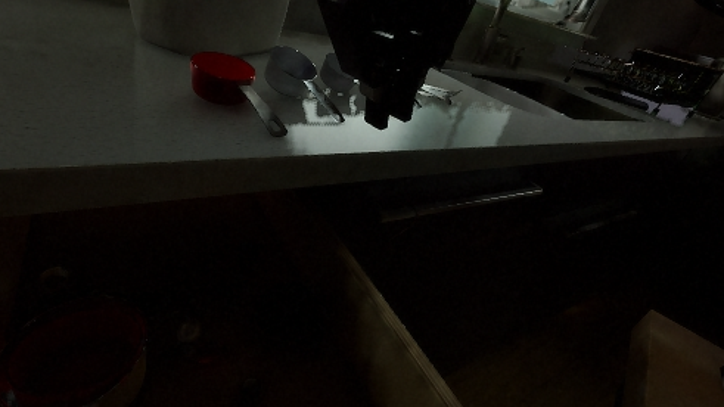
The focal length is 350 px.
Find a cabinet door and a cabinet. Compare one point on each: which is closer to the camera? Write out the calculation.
Cabinet door: pixel (571, 264), depth ~ 108.7 cm
Cabinet: pixel (527, 263), depth ~ 86.0 cm
Comparison: 86.0 < 108.7
Answer: cabinet
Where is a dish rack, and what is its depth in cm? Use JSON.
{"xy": [687, 83], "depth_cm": 129.2}
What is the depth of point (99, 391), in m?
0.226
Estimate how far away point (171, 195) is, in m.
0.273
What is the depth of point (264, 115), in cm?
33.8
